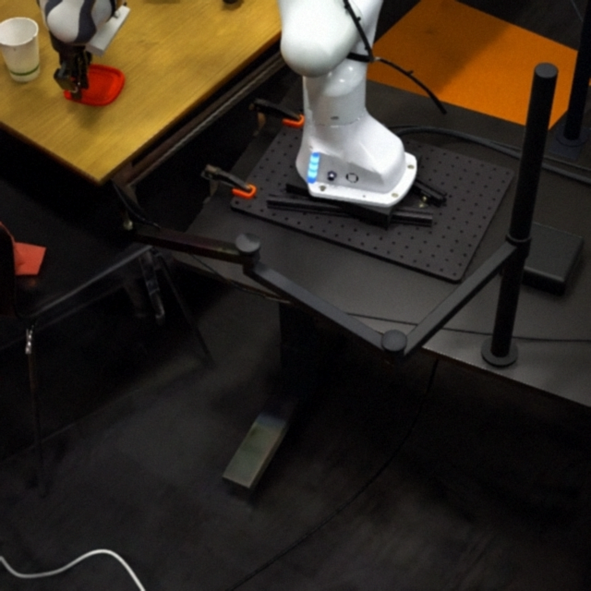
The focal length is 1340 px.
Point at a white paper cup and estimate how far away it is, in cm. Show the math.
Pixel: (23, 67)
Opposite edges: (17, 17), (21, 81)
Apparent size = √((21 − 17)² + (81 − 17)²) = 64 px
Actual size ≈ 12.8 cm
Depth = focal length × actual size / apparent size = 1340 × 12.8 / 64 = 268.0 cm
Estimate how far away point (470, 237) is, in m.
2.419
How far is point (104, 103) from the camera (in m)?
2.709
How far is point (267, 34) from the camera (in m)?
2.848
